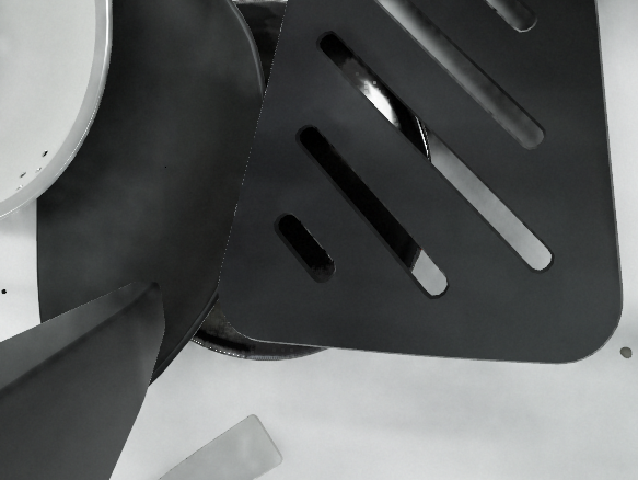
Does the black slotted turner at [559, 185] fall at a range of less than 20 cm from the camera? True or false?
True.

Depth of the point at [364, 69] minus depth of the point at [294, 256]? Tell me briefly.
3 cm behind.

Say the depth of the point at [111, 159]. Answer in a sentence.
That's 17 cm.

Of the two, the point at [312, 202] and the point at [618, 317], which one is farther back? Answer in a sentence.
The point at [312, 202] is further.

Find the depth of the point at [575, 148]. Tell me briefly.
12 cm.

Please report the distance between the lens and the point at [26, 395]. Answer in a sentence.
Its depth is about 7 cm.

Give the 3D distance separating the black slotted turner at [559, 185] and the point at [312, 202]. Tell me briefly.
Just about 5 cm.

